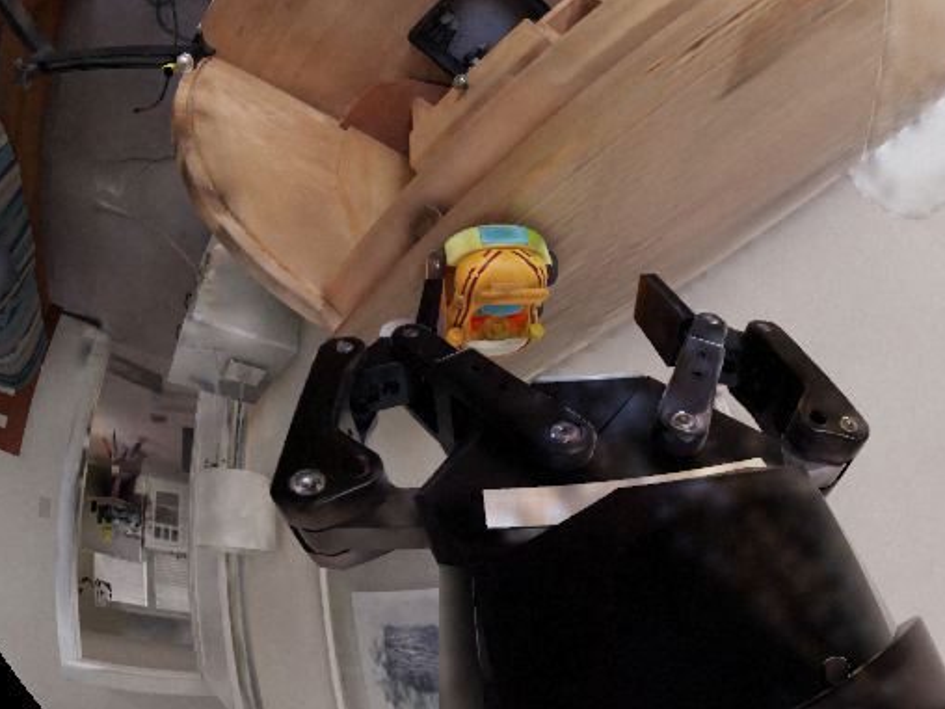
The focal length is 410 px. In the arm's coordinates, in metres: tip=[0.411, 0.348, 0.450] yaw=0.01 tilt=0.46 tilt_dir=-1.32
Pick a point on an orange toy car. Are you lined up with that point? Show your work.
Orange toy car: at (499, 309)
Spot straight below the gripper: (442, 8)
Gap right in the picture ≈ -0.004 m
Gap up in the picture ≈ -0.093 m
Picture right, in the arm's axes = (cos(yaw), sin(yaw)) = (cos(0.01), sin(0.01)) = (1.000, 0.010)
Picture up, in the arm's axes = (-sin(yaw), cos(yaw)) = (-0.010, 1.000)
Move = gap right × picture right + gap up × picture up = -0.004 × (1.000, 0.010) + (-0.093) × (-0.010, 1.000) = (-0.003, -0.093) m
New position = tip + move = (0.411, 0.348) + (-0.003, -0.093) = (0.408, 0.255) m
Length of the move = √((-0.003)² + (-0.093)²) = 0.093 m
Lined up (within 0.02 m)? 0.093 ≥ 0.02, so no
